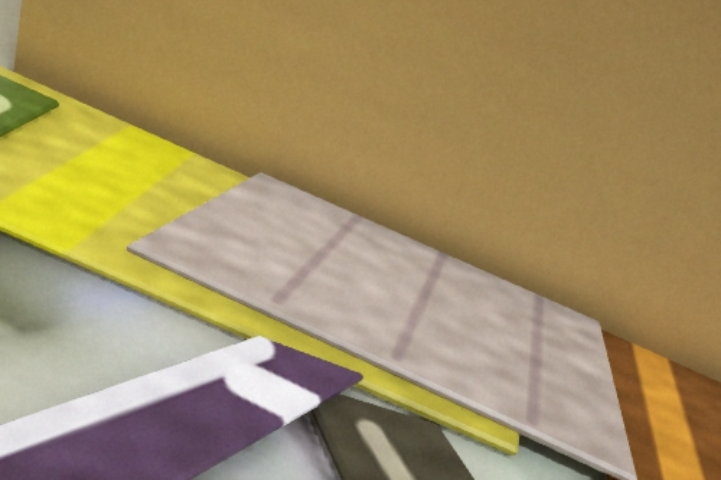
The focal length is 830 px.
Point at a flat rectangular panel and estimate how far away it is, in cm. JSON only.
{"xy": [444, 349], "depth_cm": 22.3}
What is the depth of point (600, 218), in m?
0.262
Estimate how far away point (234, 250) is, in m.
0.232
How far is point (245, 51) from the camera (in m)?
0.275
